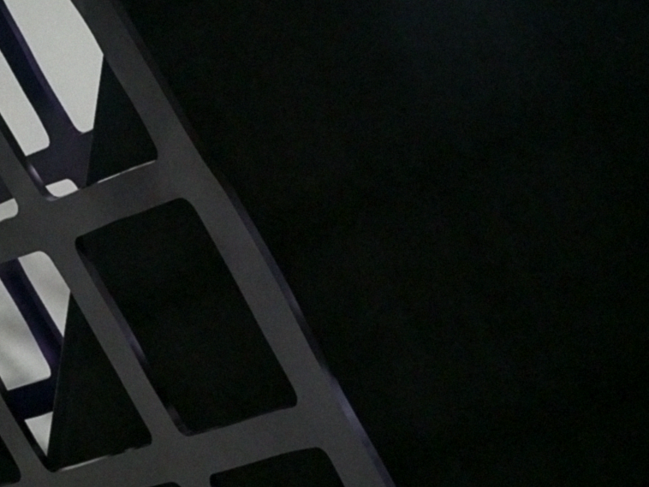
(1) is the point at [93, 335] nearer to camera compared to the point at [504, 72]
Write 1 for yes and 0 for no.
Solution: 0
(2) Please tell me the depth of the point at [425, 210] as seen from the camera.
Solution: I'd estimate 60.1 centimetres.
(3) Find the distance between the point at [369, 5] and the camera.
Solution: Somewhere near 59.4 centimetres.
